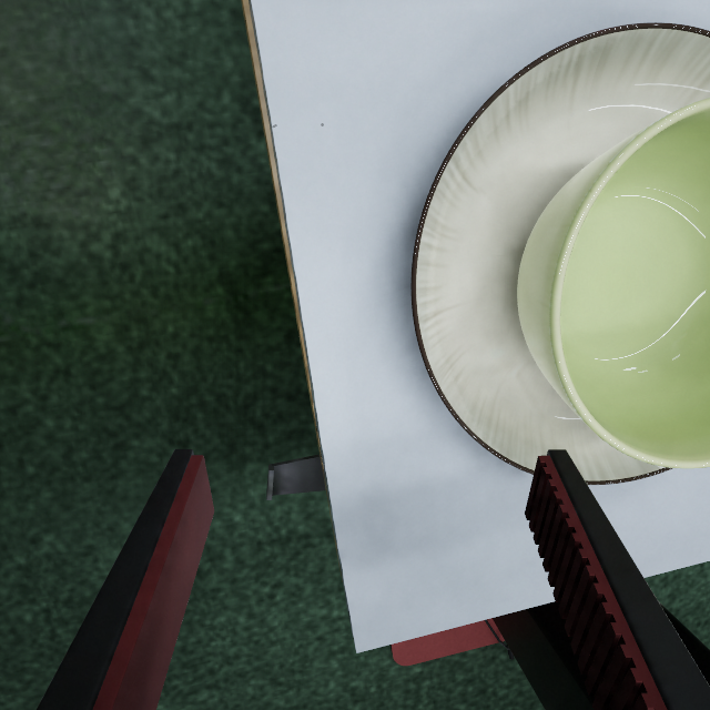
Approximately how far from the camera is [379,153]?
0.710ft

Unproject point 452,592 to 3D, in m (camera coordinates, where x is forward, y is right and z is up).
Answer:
(0.273, 0.050, -0.122)

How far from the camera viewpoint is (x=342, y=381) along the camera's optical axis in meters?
0.24

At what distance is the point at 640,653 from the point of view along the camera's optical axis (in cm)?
9.3

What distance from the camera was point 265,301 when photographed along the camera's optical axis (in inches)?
32.51

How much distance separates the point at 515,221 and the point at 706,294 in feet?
0.30

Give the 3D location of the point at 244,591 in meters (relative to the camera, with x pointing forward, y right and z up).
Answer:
(0.936, -0.194, -0.417)

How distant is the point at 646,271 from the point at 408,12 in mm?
144

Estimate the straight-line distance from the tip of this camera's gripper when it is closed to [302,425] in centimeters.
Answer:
74.0

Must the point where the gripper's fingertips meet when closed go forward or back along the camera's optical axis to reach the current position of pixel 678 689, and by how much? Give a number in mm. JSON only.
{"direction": "back", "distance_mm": 67}

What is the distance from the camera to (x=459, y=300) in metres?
0.23

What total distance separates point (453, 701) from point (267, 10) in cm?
122.5

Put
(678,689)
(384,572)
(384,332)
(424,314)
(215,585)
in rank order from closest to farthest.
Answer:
(678,689) < (424,314) < (384,332) < (384,572) < (215,585)

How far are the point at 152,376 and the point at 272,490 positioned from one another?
1.964 ft

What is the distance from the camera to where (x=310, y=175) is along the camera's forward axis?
21.4 cm

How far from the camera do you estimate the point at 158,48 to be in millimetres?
723

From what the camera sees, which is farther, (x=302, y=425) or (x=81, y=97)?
(x=302, y=425)

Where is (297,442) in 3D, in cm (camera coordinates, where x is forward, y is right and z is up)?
(88.8, -9.5, -14.6)

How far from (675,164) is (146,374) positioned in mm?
766

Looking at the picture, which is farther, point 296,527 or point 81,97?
point 296,527

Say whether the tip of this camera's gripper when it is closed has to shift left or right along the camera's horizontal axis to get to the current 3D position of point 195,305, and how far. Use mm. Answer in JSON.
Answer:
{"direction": "left", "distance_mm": 247}

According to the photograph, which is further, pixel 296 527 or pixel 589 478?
pixel 296 527

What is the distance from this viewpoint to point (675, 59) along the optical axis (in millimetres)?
204

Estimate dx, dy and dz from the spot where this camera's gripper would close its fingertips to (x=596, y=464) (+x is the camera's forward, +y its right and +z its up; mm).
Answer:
(86, 105, -22)

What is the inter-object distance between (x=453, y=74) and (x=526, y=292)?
9.6cm

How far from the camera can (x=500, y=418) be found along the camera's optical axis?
233 mm

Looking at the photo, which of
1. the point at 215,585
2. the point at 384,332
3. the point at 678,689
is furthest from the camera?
the point at 215,585
